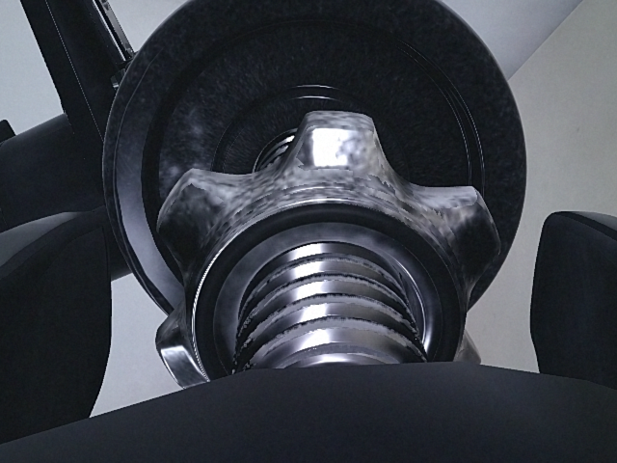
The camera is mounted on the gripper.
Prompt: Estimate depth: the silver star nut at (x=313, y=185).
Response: Maybe 11 cm.

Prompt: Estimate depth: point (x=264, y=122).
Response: Maybe 17 cm.

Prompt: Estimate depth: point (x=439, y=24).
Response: Maybe 16 cm.

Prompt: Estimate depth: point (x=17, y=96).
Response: Maybe 90 cm.

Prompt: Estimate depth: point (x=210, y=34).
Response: Maybe 16 cm.

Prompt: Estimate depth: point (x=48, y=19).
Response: Maybe 24 cm.

